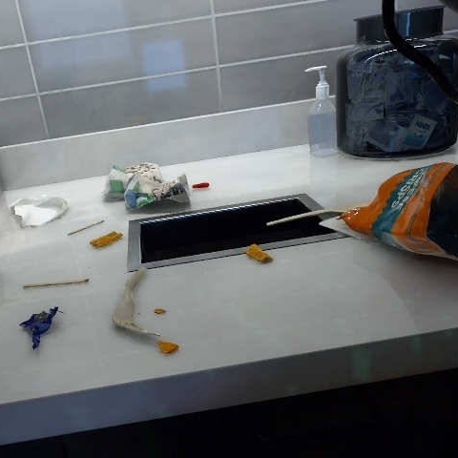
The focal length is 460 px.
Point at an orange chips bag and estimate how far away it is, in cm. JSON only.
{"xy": [411, 201], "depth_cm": 47.6}
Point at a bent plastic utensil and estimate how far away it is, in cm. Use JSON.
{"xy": [119, 318], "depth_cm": 45.0}
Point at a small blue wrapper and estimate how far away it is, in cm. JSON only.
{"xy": [40, 319], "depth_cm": 46.2}
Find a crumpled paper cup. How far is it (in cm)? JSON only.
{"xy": [143, 193], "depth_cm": 75.8}
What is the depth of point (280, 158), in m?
0.974
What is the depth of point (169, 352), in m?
0.394
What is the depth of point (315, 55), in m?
1.018
